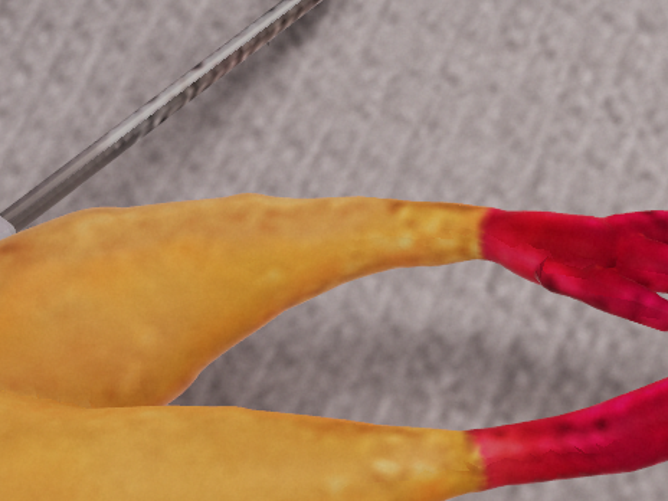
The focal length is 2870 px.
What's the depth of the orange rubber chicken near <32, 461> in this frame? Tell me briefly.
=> I'd estimate 409 millimetres.
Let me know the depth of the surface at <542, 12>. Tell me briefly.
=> 543 millimetres or so.
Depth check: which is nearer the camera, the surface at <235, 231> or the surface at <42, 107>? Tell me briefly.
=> the surface at <235, 231>
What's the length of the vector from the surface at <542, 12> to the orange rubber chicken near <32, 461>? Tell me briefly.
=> That's roughly 174 millimetres.
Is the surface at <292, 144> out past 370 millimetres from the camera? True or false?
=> true
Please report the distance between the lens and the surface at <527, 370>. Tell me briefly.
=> Approximately 494 millimetres.
